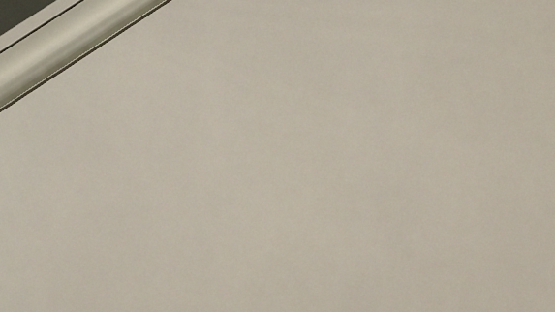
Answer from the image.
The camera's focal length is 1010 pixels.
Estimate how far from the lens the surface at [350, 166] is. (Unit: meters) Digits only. 0.271
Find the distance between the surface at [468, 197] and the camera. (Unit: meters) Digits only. 0.270
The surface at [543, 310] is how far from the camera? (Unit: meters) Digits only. 0.263
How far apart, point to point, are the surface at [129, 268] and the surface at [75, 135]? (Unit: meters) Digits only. 0.039
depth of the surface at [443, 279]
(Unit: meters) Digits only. 0.263
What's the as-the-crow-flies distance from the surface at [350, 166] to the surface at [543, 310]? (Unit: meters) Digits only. 0.061
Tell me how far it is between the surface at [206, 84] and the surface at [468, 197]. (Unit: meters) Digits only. 0.076
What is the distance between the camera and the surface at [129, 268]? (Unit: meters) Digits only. 0.259
